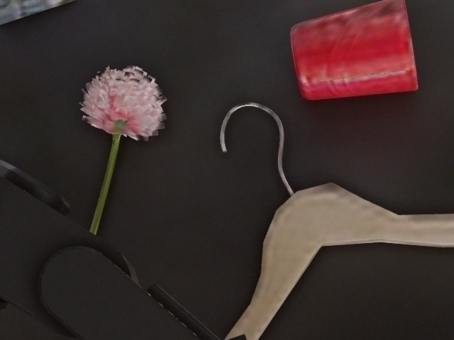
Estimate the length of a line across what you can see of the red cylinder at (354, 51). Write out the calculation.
True size: about 9.1 cm
Edge pixels: (294, 60), (412, 43)
Size in pixels = sqrt((412 - 294)^2 + (60 - 43)^2) = 119 px
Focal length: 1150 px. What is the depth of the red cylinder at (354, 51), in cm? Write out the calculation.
Distance = focal length * true size / size in pixels = 1150 * 9.1 / 119 = 87.9 cm
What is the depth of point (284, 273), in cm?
88.8
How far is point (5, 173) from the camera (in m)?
0.655
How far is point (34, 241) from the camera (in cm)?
63.7
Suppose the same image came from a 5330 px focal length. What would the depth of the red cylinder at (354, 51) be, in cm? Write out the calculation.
Distance = focal length * true size / size in pixels = 5330 * 9.1 / 119 = 407.6 cm
